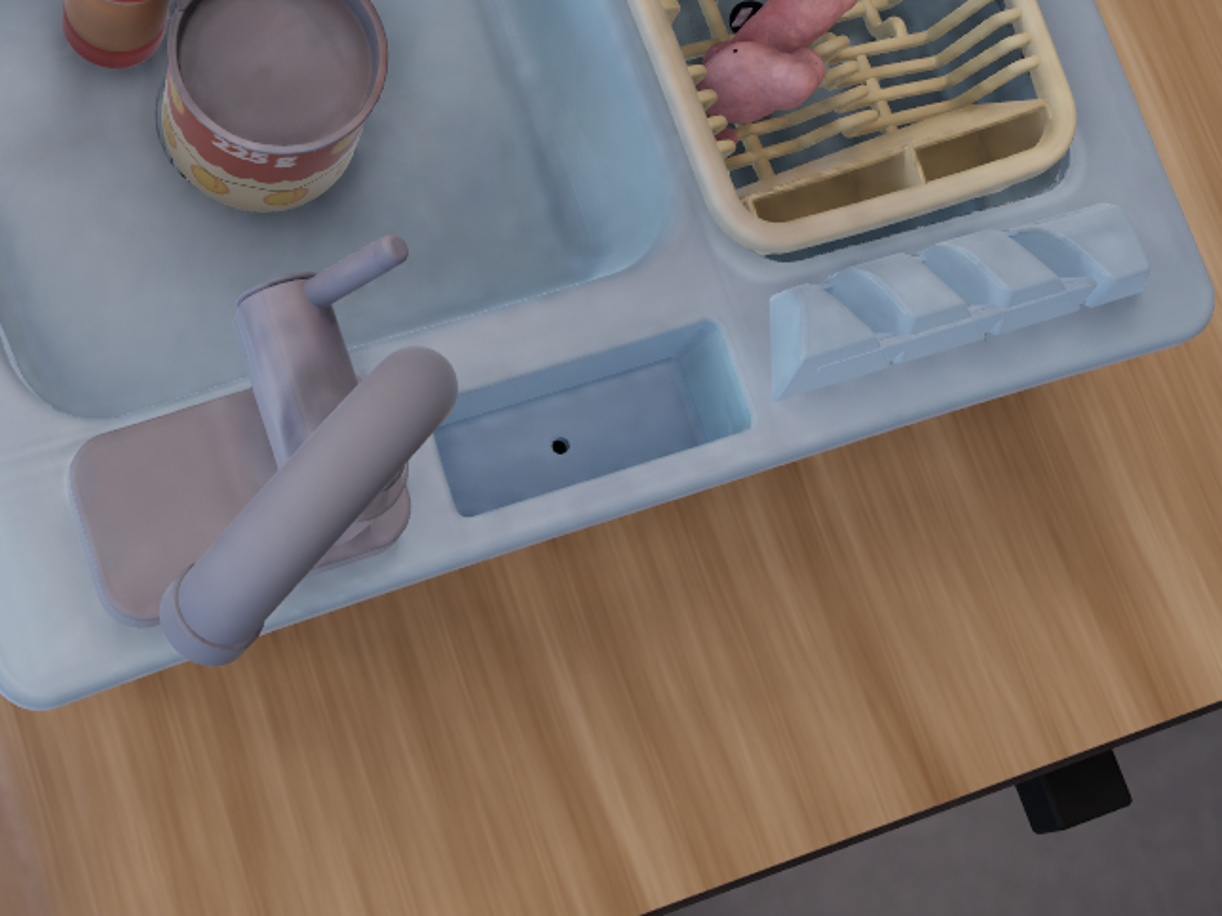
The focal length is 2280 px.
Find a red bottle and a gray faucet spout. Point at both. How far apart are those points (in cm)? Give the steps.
Red bottle: pixel (130, 21), depth: about 68.7 cm
Gray faucet spout: pixel (240, 557), depth: about 46.9 cm
Difference in the image plane: about 14.1 cm
Depth difference = 68.7 - 46.9 = 21.8 cm
Total distance = sqrt(difference in the image plane^2 + depth difference^2) = sqrt(14.1^2 + 21.8^2) = 26.0 cm
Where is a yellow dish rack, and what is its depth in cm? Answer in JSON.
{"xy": [947, 152], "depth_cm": 75.3}
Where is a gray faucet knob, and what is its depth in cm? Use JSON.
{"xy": [363, 261], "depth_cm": 58.5}
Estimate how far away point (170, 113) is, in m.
0.696
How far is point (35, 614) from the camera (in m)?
0.609
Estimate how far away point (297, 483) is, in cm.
47.0
